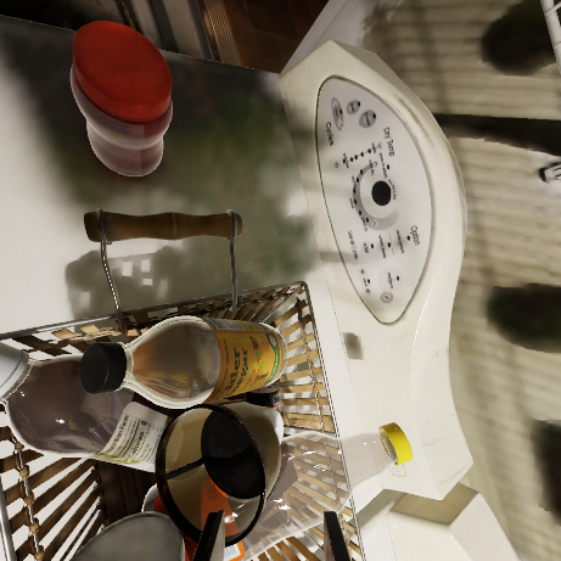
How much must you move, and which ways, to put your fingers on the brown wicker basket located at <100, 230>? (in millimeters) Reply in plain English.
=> 112 mm to the left, 155 mm up and 34 mm forward, gripper frame.
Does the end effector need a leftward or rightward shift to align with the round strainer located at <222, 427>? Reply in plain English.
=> I'd say left.
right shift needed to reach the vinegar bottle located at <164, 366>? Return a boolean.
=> False
